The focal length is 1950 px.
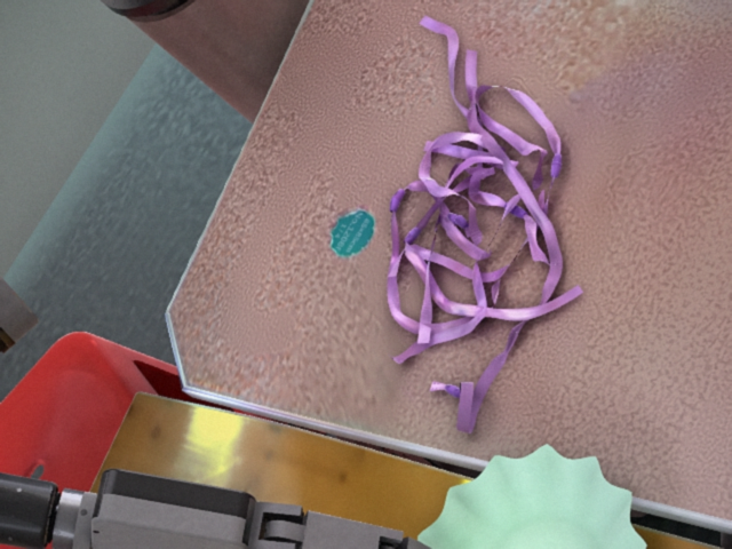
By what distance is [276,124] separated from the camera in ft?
6.058

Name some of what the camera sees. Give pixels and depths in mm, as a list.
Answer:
- purple ribbon (554,276): 1563 mm

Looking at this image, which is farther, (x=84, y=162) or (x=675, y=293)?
(x=84, y=162)

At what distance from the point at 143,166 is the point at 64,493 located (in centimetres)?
173.3

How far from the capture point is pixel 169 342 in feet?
9.556

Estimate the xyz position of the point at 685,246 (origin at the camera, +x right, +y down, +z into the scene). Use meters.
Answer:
(0.248, -0.022, 1.513)

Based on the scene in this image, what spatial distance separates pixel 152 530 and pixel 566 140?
0.502 meters

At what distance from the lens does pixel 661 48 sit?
161.9 cm

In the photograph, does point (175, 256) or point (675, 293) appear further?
point (175, 256)

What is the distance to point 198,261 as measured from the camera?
182.1 cm

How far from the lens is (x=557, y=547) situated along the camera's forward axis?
4.743 feet

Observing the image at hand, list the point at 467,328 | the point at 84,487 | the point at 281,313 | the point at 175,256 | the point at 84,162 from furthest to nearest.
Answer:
the point at 84,162 → the point at 175,256 → the point at 84,487 → the point at 281,313 → the point at 467,328

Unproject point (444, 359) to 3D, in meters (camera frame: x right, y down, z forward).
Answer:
(0.064, 0.070, 1.599)

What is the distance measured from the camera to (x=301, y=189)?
178.7 cm

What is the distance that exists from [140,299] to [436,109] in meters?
1.337

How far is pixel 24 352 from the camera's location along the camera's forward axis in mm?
3091

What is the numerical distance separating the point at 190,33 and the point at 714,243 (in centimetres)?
61.8

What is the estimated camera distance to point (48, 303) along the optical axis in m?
3.112
